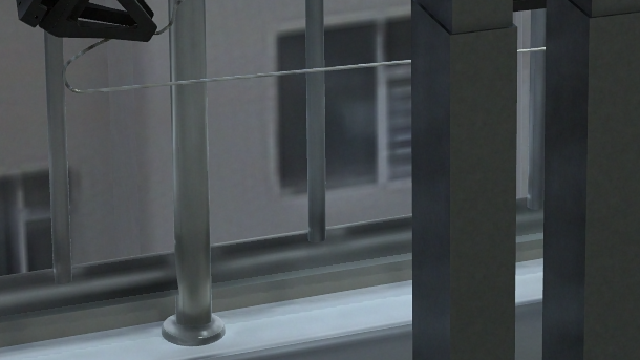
Q1. Find the depth of the spot at x=638, y=114.
A1. approx. 6.8 feet

Q2. What's the depth of the metal balcony railing @ x=5, y=300 in this frame?
A2. approx. 11.1 feet

Q3. If I'm looking through this camera, how far away is the spot at x=143, y=278?
A3. approx. 11.3 feet

Q4. Camera distance of the spot at x=209, y=256?
A4. approx. 11.3 feet

Q5. Need the farther of the spot at x=590, y=211 and the spot at x=203, y=309 from the camera.
A5. the spot at x=203, y=309

Q6. The spot at x=16, y=276 closer than the spot at x=514, y=248?
A6. no

